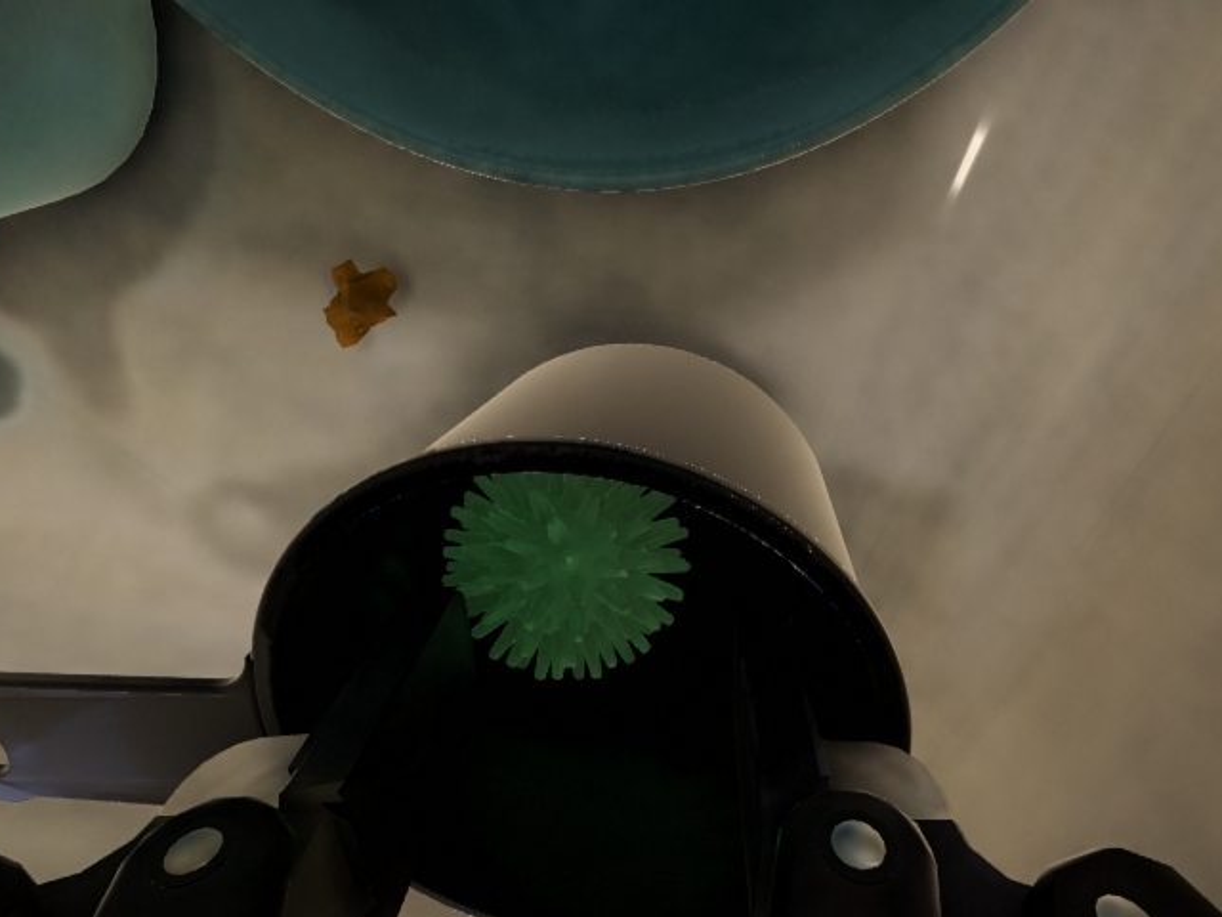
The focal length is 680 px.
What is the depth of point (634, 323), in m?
0.139
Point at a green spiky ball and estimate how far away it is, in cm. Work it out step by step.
Location: (571, 526)
Opposite edges: (446, 569), (673, 584)
Size in pixels = √((673 − 446)² + (584 − 569)²) = 227 px
Real size ≈ 3.8 cm
Depth = focal length × real size / size in pixels = 680 × 3.8 / 227 = 11.4 cm
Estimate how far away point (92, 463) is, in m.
0.160
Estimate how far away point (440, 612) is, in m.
0.089
